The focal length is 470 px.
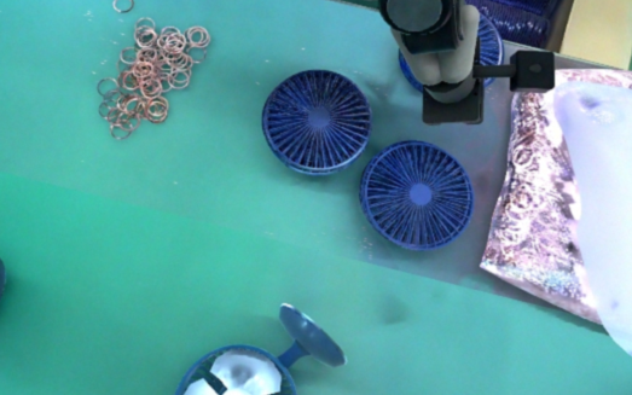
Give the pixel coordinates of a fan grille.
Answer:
[418,192]

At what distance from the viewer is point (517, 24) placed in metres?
1.255

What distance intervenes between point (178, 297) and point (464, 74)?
1.470 feet

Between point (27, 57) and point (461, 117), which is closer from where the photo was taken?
point (461, 117)

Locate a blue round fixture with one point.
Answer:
[254,381]

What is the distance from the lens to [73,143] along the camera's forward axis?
0.668 metres

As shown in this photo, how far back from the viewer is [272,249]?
64.9 centimetres

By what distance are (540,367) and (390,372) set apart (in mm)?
201

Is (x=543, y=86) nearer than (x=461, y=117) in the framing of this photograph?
Yes

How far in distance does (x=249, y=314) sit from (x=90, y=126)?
351 millimetres

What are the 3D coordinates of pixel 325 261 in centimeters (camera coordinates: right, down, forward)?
(1.3, 8.7, 64.9)

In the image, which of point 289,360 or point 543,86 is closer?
point 543,86

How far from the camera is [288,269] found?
0.644 meters

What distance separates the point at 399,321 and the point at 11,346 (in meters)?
0.496

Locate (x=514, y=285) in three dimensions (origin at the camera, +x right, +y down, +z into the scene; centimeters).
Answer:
(27.4, 12.2, 65.4)

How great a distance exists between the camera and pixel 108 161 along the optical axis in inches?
26.17

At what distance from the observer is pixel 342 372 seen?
618mm

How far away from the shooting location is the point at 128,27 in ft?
2.338

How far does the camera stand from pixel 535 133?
0.656 meters
